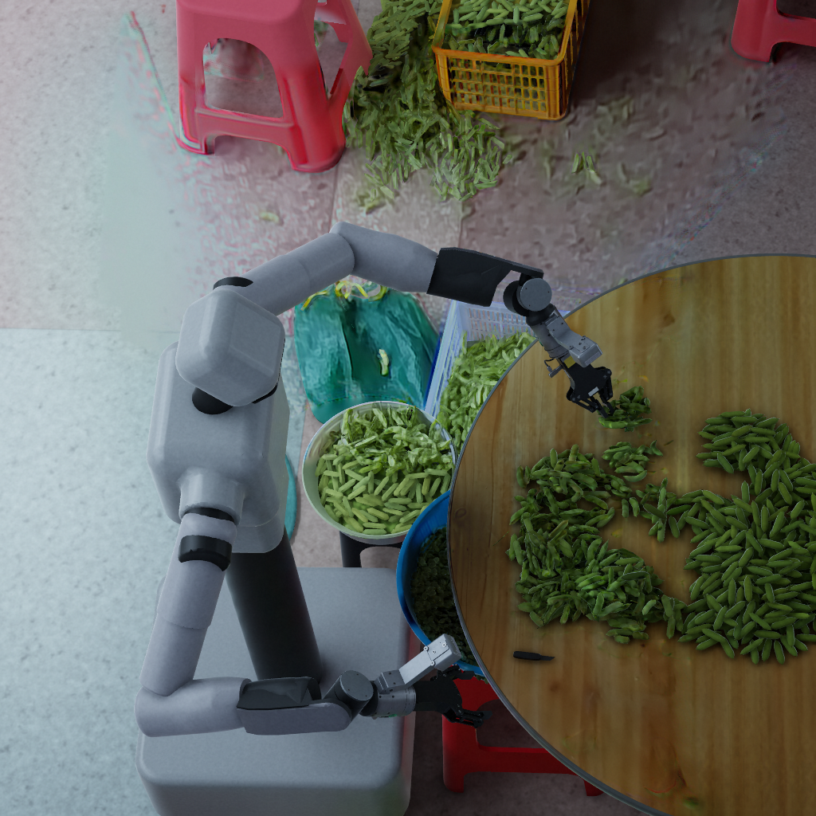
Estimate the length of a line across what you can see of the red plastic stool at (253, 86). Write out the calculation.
Real size ≈ 40.6 cm
Edges: (178, 86), (351, 86)
Size in the image = 351 - 178 = 173 px
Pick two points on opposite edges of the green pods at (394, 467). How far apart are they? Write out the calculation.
Real size ≈ 27.3 cm
Edges: (318, 483), (450, 456)
Size in the image = √((450 - 318)² + (483 - 456)²) = 135 px
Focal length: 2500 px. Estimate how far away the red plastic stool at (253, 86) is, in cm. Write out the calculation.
Depth = focal length × real size / size in the image = 2500 × 40.6 / 173 = 586.7 cm
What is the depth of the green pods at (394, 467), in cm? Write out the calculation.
Depth = focal length × real size / size in the image = 2500 × 27.3 / 135 = 505.6 cm
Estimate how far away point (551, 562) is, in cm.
434.8
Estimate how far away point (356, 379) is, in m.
5.450
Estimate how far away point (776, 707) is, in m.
4.213
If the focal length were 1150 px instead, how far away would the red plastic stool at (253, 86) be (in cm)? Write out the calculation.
Depth = focal length × real size / size in the image = 1150 × 40.6 / 173 = 269.9 cm
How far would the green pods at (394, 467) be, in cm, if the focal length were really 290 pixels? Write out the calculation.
Depth = focal length × real size / size in the image = 290 × 27.3 / 135 = 58.6 cm
